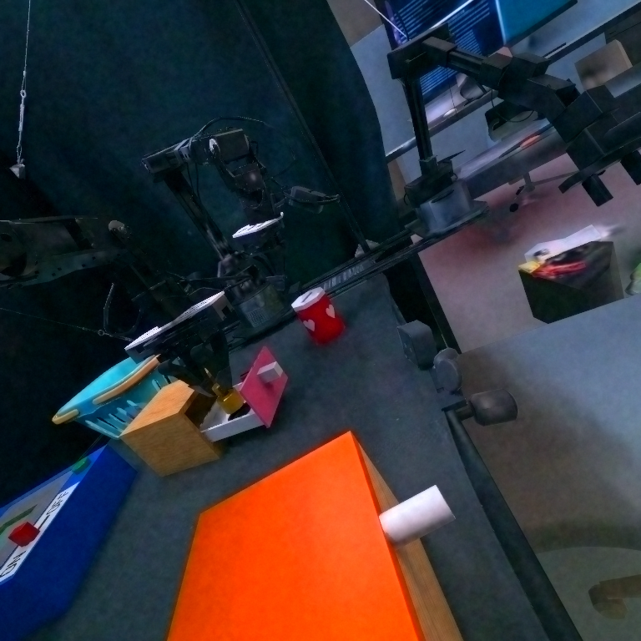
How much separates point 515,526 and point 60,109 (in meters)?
1.196

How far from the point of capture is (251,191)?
0.451m

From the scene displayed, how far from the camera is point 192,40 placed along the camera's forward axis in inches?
29.40

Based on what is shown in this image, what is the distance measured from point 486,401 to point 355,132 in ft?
2.758

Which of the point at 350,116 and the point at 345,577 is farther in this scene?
the point at 350,116

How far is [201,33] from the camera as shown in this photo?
0.737 meters

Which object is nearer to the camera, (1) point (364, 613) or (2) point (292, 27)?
(1) point (364, 613)

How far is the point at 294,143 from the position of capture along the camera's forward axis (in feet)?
2.721

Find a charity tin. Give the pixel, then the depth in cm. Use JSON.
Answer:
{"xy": [319, 325], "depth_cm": 56.5}

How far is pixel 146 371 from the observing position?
0.605m

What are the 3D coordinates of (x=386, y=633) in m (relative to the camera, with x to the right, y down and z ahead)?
(0.022, 0.107, 0.108)

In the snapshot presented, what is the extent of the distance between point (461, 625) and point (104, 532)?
1.528 ft

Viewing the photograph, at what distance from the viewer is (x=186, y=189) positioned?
73.5 cm

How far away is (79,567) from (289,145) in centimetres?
62.6

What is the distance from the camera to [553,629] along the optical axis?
160mm

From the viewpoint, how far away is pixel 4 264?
0.846ft

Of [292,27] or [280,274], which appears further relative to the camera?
[292,27]

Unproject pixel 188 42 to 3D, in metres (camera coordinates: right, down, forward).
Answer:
(-0.315, -0.661, 0.750)

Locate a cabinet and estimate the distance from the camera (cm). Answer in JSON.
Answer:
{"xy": [174, 441], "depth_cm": 43.9}
